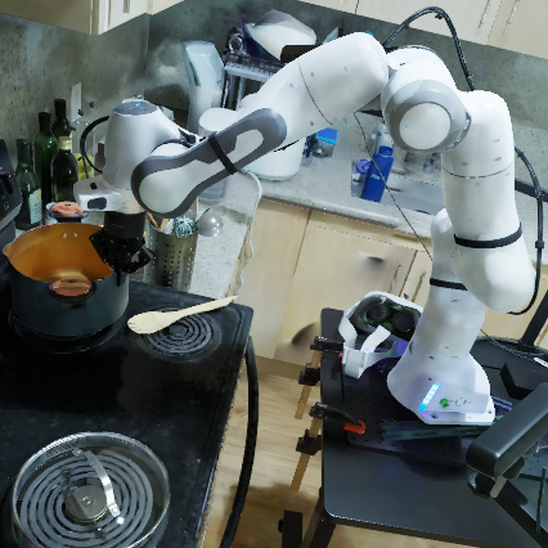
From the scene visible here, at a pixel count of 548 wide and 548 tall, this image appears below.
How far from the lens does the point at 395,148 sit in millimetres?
2562

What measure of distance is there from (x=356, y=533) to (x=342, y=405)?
1.012 m

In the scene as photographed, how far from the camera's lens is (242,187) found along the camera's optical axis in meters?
2.057

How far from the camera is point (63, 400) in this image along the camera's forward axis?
1.077 meters

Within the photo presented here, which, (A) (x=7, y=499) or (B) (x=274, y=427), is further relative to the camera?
(B) (x=274, y=427)

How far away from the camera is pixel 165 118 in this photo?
95.7 cm

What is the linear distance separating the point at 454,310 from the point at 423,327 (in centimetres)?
7.3

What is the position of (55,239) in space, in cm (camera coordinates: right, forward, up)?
(-45.7, 125.0, 7.2)

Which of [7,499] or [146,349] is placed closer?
[7,499]

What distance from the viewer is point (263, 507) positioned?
2.031 meters

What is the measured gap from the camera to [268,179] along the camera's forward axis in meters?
2.153

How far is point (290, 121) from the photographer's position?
2.802 feet

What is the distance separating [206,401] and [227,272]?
1.719 ft

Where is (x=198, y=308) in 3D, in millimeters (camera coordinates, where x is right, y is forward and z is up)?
(-170, 1346, -77)

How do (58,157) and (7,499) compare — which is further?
(58,157)

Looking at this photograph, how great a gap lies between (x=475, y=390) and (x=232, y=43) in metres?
1.660

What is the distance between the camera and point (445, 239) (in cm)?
106.4
